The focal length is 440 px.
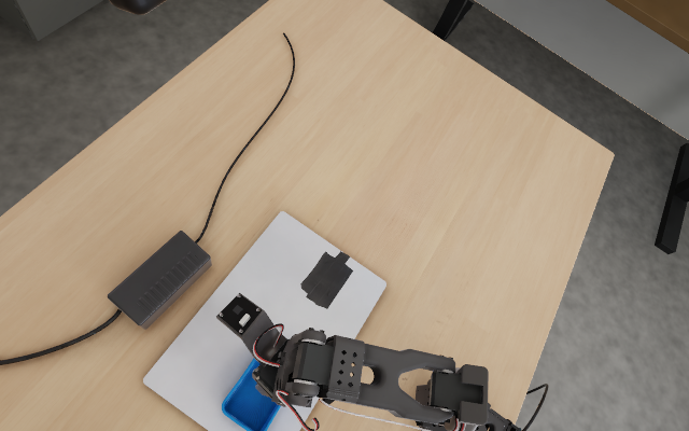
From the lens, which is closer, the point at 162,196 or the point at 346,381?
the point at 346,381

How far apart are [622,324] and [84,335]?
5.816 ft

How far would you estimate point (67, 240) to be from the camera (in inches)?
23.55

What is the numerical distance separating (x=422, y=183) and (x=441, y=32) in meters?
1.455

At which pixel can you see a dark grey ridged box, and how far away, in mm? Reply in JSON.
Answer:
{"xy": [165, 265], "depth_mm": 572}

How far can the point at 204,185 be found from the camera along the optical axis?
26.63 inches

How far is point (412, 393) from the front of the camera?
62.0 centimetres

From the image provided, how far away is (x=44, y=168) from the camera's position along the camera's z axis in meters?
1.383

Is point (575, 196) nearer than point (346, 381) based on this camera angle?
No

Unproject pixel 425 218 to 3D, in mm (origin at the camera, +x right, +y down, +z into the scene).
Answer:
(139, 5, 744)

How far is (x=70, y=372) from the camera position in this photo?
1.761 feet

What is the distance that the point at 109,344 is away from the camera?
559mm

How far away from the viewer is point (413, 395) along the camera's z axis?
24.38 inches

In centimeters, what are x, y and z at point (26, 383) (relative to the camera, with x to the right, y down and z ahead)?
(-38.2, 20.1, 52.2)

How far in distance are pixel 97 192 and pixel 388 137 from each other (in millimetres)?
482

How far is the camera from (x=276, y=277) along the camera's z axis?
25.08 inches

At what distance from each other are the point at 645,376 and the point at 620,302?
0.885 feet

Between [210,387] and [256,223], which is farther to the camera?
[256,223]
